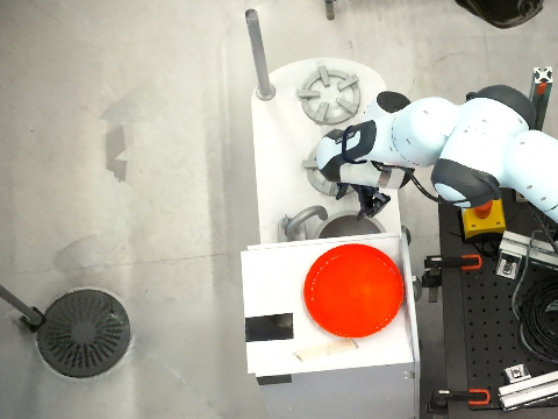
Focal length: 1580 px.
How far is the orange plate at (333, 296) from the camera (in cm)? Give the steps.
Actual size ≈ 18.3 cm
Edge pixels: (303, 290), (403, 290)
Size in pixels = 403 − 303 = 100 px
Distance = focal length × actual size / size in pixels = 1580 × 18.3 / 100 = 289.1 cm
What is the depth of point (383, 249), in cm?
292.8
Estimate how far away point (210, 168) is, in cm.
390.4
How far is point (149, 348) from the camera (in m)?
3.731
